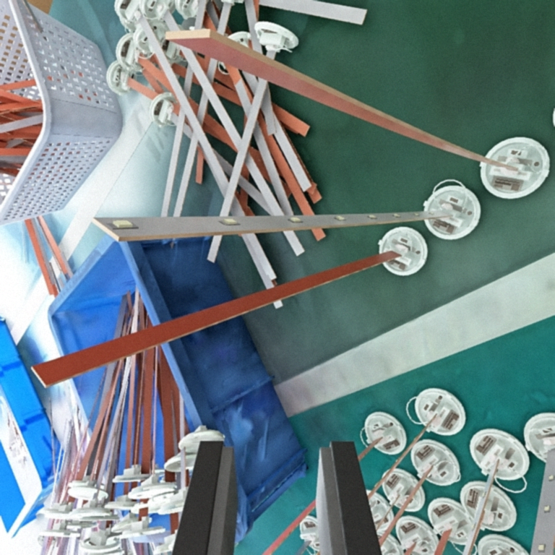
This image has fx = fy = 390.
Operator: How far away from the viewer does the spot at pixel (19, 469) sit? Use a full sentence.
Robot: From the look of it, the spot at pixel (19, 469) is 1.187 m from the camera.
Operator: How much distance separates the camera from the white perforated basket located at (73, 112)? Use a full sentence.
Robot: The distance between the lens and the white perforated basket located at (73, 112) is 0.493 m.
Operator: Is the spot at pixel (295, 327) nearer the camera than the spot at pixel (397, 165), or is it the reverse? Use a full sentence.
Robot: Weighing the spot at pixel (295, 327) against the spot at pixel (397, 165) for camera distance, the nearer is the spot at pixel (397, 165).
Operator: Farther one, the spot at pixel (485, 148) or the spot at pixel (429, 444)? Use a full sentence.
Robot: Of the spot at pixel (485, 148) and the spot at pixel (429, 444), the camera is farther from the spot at pixel (429, 444).
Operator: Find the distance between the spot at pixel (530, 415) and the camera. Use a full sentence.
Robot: The range from the camera to the spot at pixel (530, 415) is 0.298 m.
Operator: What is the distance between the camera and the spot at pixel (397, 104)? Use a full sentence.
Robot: From the lens, the spot at pixel (397, 104) is about 0.323 m away.
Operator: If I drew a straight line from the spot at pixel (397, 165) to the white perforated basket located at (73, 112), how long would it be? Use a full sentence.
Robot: The direct distance between the spot at pixel (397, 165) and the white perforated basket located at (73, 112) works out to 0.413 m.
